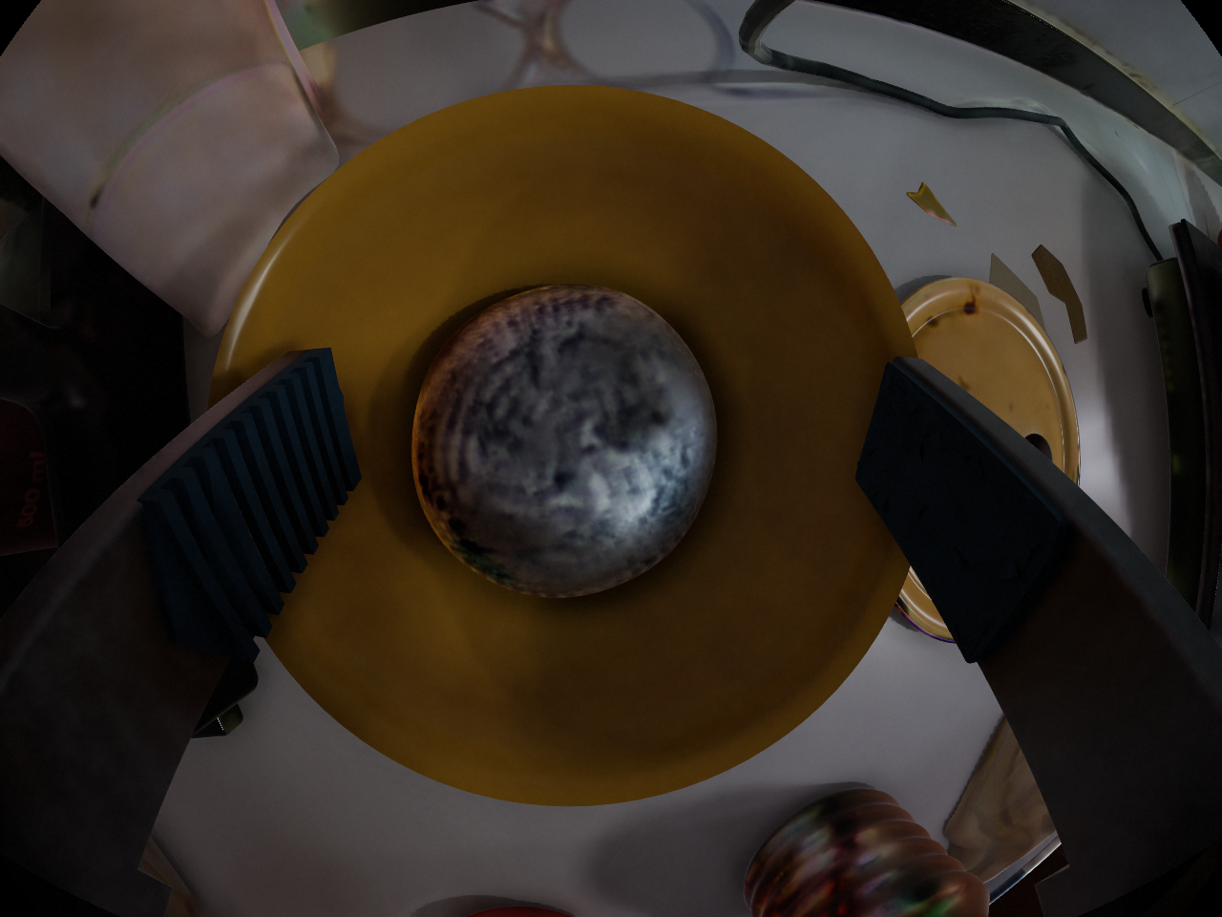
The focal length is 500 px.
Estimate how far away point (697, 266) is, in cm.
12.4
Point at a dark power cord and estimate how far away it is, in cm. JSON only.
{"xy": [763, 10], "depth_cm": 7.9}
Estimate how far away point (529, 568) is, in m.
0.118
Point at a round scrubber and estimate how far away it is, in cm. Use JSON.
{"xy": [580, 377], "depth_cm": 11.5}
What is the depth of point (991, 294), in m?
0.166
